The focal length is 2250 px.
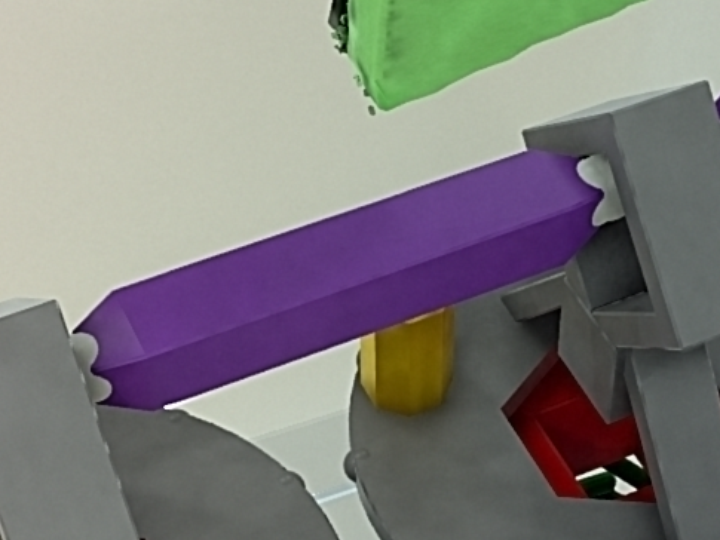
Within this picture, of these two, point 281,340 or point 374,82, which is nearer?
point 374,82

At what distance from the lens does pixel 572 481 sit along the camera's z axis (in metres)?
0.26

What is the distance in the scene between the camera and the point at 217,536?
0.821 feet

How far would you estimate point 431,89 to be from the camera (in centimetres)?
16.2

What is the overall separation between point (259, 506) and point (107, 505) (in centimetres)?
4.7

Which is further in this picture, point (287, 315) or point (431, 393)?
point (431, 393)

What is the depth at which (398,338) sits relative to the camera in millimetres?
252

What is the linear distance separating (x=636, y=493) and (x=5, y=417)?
0.09 metres

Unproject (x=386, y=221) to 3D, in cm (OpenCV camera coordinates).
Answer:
(0.3, -0.5, 22.1)

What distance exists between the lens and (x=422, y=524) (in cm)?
25.1

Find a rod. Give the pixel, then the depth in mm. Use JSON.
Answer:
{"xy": [327, 273], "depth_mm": 217}

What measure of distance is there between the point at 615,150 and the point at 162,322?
4.8cm

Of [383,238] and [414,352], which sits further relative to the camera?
[414,352]

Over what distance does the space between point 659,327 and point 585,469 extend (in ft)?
0.18

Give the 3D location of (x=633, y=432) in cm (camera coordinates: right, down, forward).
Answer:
(3.4, 2.0, 27.9)

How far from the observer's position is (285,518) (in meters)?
0.25

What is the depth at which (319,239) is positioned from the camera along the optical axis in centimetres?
21.9

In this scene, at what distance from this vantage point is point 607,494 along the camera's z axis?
29.9 centimetres
